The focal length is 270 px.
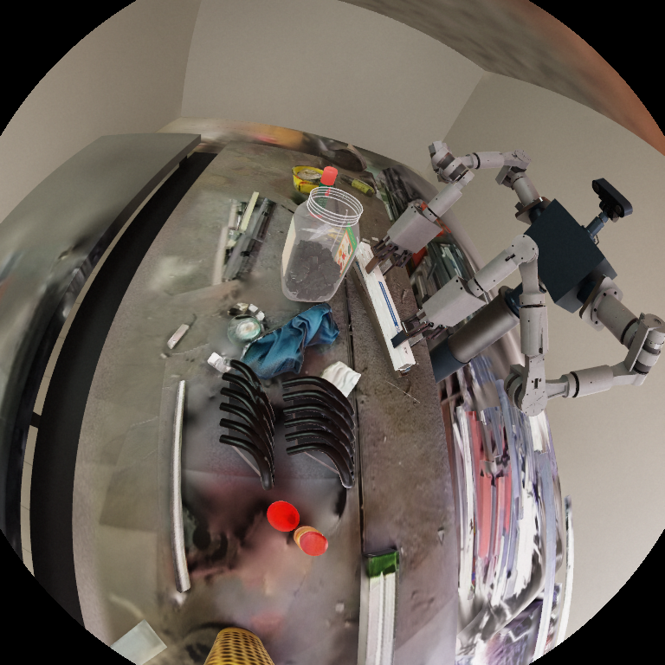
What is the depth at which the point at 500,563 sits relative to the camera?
76.8 cm

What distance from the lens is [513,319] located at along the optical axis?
0.779m

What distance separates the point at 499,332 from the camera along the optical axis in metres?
0.848

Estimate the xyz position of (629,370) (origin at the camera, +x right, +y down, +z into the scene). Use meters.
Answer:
(0.686, 0.087, 0.331)

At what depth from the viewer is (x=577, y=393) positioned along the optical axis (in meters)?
0.390

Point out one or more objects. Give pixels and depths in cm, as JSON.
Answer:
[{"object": "red container", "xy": [280, 511], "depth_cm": 37.9}, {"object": "grey rod", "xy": [174, 509], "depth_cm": 34.6}, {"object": "clear plastic jar", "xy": [310, 273], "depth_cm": 59.6}, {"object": "long white bar", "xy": [384, 300], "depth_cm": 62.1}]

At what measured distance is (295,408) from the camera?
49.2 cm

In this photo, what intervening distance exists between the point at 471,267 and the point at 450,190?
1.641m

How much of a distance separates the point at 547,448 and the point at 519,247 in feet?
5.327

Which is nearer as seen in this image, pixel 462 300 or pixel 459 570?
pixel 462 300

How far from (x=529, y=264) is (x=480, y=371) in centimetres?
115.6

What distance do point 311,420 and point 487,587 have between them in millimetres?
1419

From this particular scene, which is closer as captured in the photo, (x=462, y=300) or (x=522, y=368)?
(x=462, y=300)

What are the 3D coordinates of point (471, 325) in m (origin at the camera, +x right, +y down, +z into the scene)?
(0.541, -0.029, 0.939)

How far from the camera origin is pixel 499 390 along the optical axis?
1115 mm

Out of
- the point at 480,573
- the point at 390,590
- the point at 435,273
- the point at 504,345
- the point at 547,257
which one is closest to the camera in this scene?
the point at 390,590

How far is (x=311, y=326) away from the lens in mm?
626

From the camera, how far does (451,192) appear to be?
473mm
